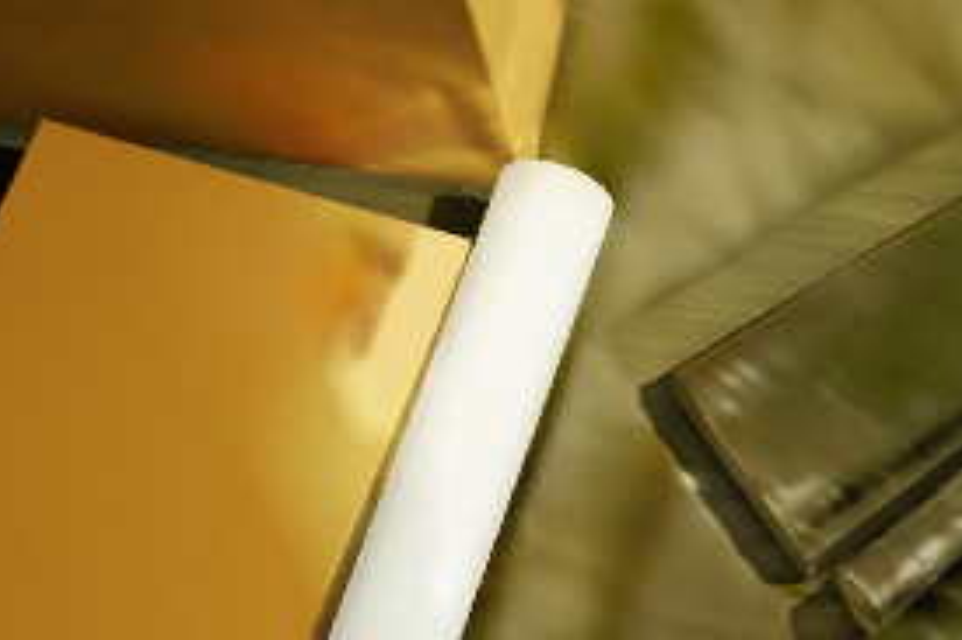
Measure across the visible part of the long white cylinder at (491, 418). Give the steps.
Actual span ~ 6.4 cm
Endpoints: (420, 392), (531, 433)
Apparent span = sqrt((531 - 420)**2 + (433 - 392)**2) = 118 px
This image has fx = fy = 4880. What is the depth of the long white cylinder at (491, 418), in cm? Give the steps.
Depth = focal length * actual span / apparent span = 4880 * 6.4 / 118 = 264.7 cm
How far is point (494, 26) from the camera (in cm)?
263.9
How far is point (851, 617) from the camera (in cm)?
263.2
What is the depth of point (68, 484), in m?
2.631
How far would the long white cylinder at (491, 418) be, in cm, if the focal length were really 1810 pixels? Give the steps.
Depth = focal length * actual span / apparent span = 1810 * 6.4 / 118 = 98.2 cm
